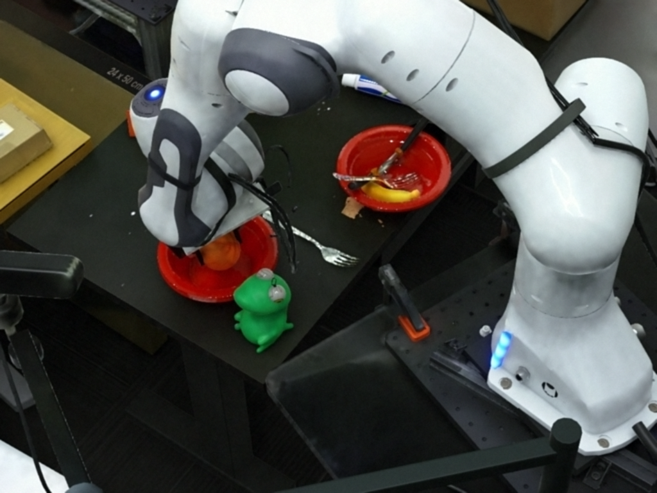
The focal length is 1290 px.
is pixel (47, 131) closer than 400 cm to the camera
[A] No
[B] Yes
[B] Yes
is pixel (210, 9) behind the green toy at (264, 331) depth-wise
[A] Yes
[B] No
[B] No
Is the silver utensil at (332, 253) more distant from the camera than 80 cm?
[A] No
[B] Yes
[B] Yes
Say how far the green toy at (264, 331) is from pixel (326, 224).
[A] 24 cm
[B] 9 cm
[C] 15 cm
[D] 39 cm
[A] 24 cm
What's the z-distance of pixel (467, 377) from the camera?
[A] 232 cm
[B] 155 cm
[B] 155 cm
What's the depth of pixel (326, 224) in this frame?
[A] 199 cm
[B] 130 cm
[A] 199 cm
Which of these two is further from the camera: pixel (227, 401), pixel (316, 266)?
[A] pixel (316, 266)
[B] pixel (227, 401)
[B] pixel (227, 401)
